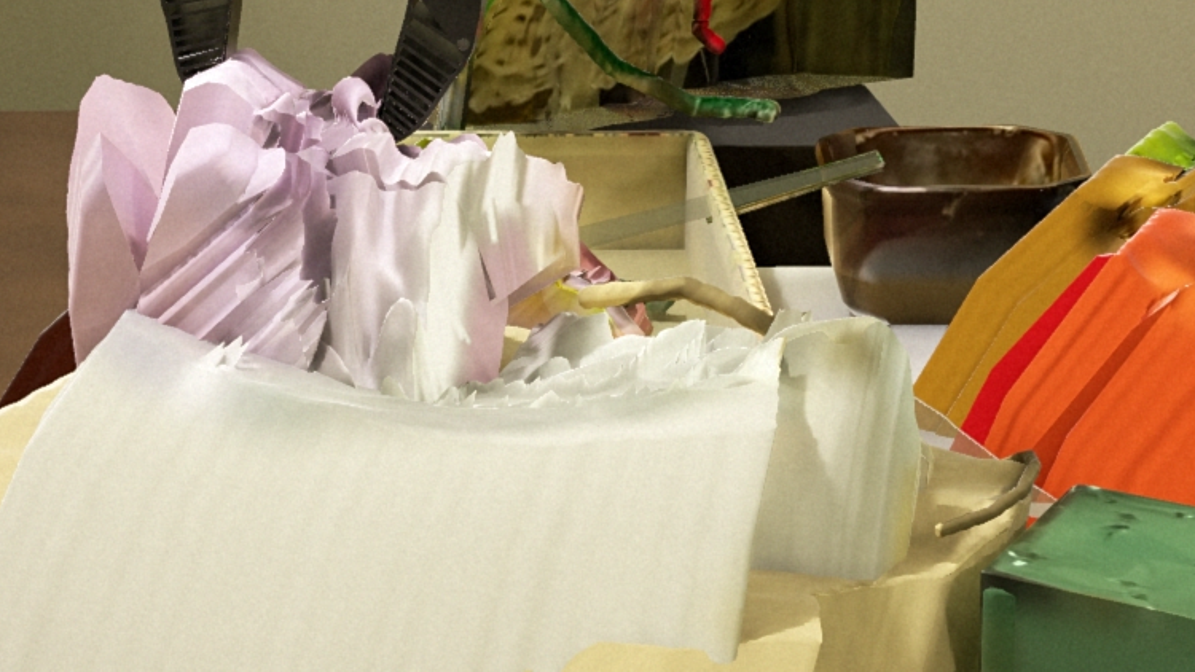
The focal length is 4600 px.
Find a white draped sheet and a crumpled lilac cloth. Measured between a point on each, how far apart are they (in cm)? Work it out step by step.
White draped sheet: at (196, 504), depth ≈ 131.9 cm
Crumpled lilac cloth: at (281, 214), depth ≈ 137.8 cm
Offset in the image plane ≈ 8.4 cm
Depth offset = 137.8 - 131.9 = 5.9 cm
Total distance = √(offset in the image plane² + depth offset²) = √(8.4² + 5.9²) = 10.3 cm
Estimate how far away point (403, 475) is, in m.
1.319
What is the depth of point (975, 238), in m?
2.042
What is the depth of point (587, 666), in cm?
128.8
